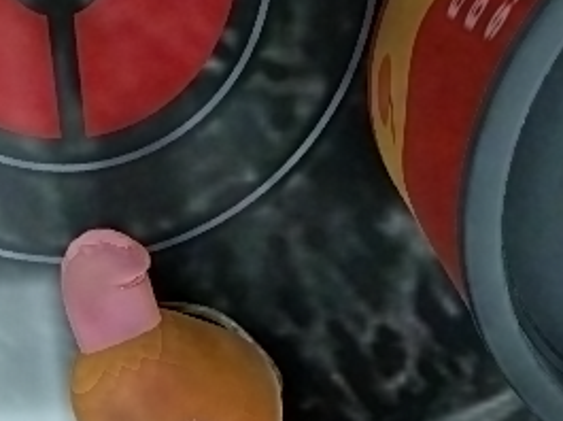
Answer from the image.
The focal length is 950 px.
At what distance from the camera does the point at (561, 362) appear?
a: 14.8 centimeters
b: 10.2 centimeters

b

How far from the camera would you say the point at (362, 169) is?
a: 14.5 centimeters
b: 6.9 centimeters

a

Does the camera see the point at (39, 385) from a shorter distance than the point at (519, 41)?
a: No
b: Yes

a

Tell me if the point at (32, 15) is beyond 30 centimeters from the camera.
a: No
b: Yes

a

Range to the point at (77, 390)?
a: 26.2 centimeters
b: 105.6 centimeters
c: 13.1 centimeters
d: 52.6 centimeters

c

